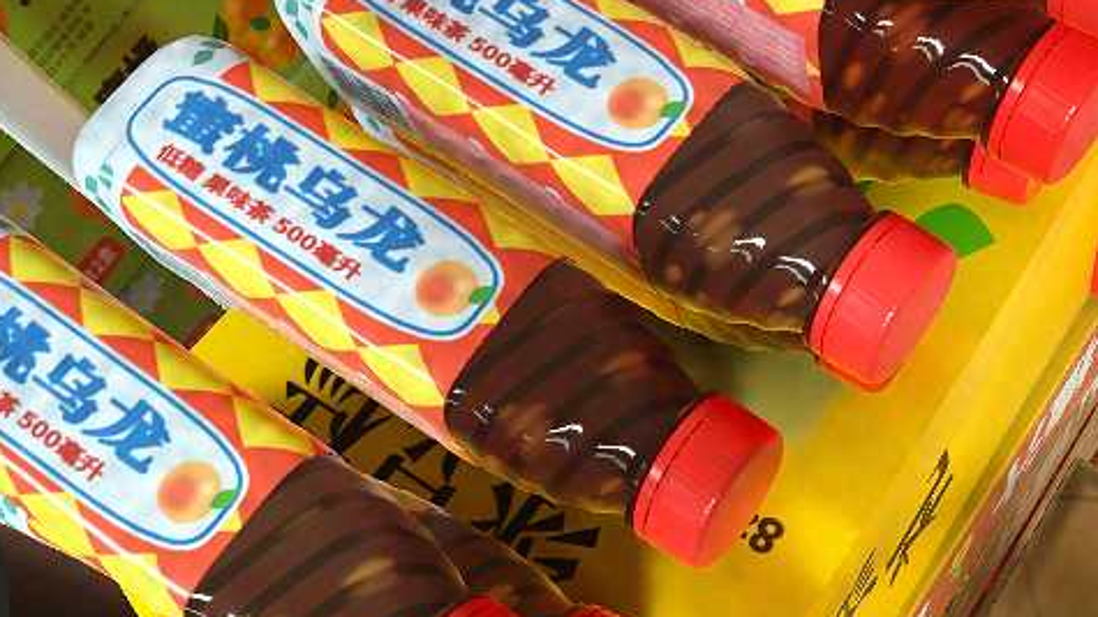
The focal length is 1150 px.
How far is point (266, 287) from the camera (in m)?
0.28
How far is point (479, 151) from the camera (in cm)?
30.9
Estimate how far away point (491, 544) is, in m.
0.32
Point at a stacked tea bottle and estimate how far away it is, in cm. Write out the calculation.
Pixel: (597, 121)
Edges: (553, 228), (677, 30)
Span in pixels = sqrt((677 - 553)^2 + (228 - 30)^2) = 234 px
Actual span ≈ 6.3 cm
Depth = focal length * actual span / span in pixels = 1150 * 6.3 / 234 = 31.0 cm
